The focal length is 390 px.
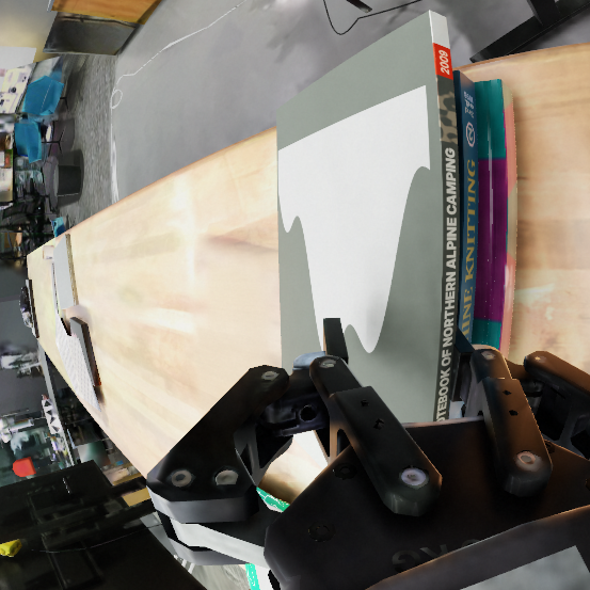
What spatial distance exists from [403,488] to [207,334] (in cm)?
40.4

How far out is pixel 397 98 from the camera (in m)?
0.136

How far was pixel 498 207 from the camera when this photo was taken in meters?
0.177

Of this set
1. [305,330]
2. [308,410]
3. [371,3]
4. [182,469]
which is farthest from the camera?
[371,3]

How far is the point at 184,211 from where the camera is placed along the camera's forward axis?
45.7 cm

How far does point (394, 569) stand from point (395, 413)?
10.7cm

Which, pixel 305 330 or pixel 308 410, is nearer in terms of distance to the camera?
pixel 308 410

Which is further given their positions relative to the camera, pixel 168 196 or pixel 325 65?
pixel 325 65

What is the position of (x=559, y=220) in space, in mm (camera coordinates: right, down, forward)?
(140, -40, 173)

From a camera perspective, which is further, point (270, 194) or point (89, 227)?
point (89, 227)

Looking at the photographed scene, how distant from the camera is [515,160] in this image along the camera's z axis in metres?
0.182

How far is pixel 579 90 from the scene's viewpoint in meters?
0.149

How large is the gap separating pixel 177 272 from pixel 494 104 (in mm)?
414

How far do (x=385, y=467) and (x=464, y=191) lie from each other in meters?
0.144

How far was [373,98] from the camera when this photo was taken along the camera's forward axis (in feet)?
0.488

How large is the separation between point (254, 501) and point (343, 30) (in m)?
1.697

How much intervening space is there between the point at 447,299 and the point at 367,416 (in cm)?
6.2

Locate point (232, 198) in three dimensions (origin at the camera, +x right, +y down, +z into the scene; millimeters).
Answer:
(-63, -95, 380)

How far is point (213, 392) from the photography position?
1.512 feet

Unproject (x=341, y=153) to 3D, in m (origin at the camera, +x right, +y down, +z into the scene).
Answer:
(0.022, -0.067, 0.177)

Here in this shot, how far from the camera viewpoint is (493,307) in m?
0.187

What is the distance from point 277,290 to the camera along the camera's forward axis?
346 mm

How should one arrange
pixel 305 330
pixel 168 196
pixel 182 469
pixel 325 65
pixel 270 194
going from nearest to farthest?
pixel 182 469
pixel 305 330
pixel 270 194
pixel 168 196
pixel 325 65
